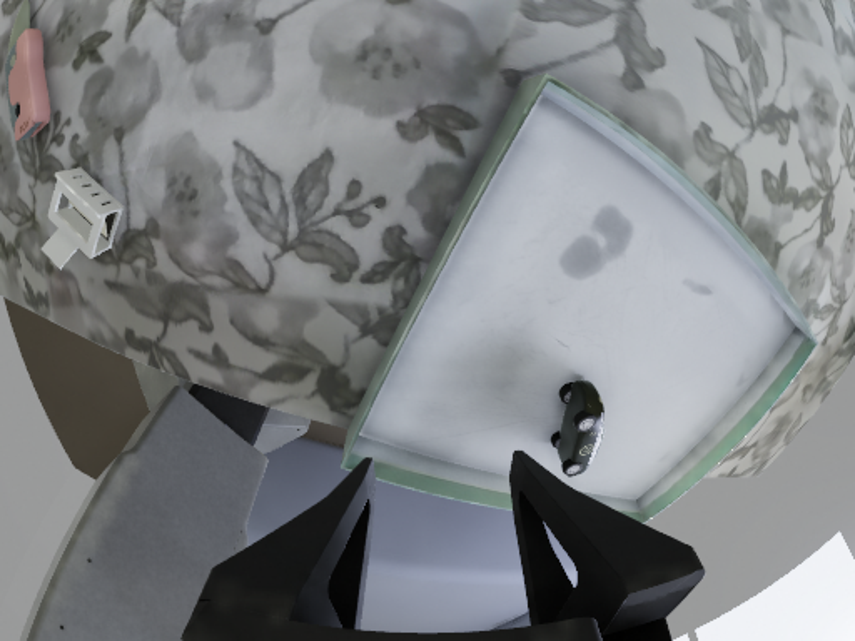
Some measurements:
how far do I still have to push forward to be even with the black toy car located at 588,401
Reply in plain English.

66 millimetres in the pointing direction.

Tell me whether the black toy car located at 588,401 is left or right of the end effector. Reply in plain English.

Right, as far as I can tell.

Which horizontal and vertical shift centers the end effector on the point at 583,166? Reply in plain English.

Translate 67 millimetres right and 106 millimetres up.

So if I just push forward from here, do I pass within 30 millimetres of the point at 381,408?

No.

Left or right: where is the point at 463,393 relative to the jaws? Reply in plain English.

right

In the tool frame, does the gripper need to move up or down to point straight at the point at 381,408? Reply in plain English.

You'd move down.

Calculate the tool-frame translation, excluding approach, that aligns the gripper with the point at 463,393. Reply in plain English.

Move the gripper 16 millimetres right and 26 millimetres down.

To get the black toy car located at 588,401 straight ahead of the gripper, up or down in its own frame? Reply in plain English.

Shift down.

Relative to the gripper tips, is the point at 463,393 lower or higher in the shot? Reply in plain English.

In the shot, the point at 463,393 appears higher than the gripper tips.

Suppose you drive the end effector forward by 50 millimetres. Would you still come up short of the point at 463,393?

Yes.

